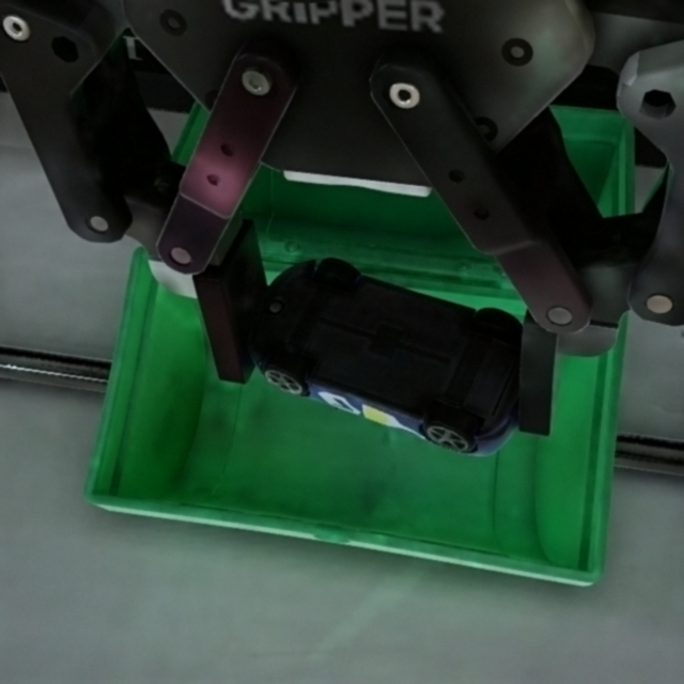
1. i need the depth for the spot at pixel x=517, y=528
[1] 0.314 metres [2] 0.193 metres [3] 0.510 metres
[1] 0.314 metres
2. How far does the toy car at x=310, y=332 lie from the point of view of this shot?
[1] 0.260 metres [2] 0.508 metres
[1] 0.260 metres
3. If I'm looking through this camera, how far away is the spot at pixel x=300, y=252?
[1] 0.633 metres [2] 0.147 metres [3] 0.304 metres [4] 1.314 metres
[3] 0.304 metres
